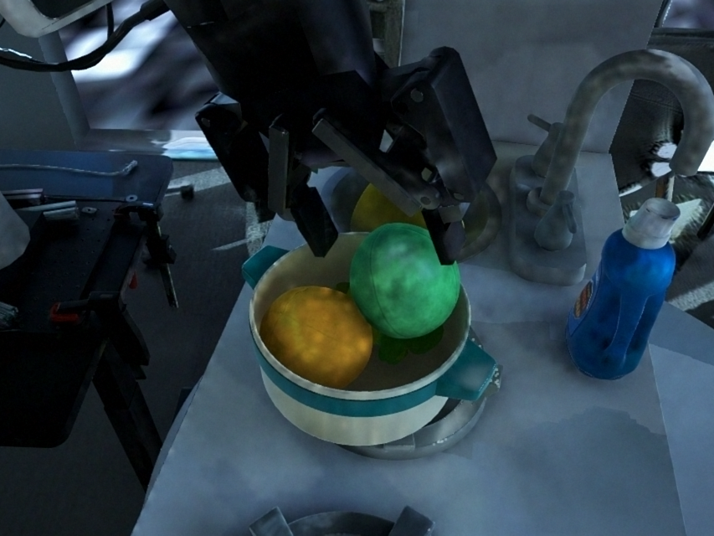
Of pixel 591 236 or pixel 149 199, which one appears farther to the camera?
pixel 149 199

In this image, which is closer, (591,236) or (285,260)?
(285,260)

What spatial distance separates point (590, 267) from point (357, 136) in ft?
0.983

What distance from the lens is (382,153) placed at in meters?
0.267

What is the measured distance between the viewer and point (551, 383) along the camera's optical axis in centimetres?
40.8

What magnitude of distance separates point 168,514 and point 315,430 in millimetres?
97

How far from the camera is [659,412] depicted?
395mm

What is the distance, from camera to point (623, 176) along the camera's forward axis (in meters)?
1.877

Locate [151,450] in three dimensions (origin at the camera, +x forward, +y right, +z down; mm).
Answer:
(1279, -437, 388)

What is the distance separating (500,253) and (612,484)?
20.2 cm

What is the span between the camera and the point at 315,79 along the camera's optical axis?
258 millimetres

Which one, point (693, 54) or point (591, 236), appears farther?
point (693, 54)

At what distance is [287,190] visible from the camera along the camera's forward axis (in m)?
0.319

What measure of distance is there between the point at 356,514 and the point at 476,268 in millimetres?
228

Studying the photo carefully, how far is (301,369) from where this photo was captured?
323mm

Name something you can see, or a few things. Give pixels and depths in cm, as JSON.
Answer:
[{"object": "green ball", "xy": [408, 265], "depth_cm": 31.9}, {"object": "blue bottle", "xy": [640, 281], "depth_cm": 34.8}]

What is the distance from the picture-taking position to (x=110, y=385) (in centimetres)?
109.2

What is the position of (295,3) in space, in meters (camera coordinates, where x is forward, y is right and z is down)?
(0.222, -0.023, -0.097)
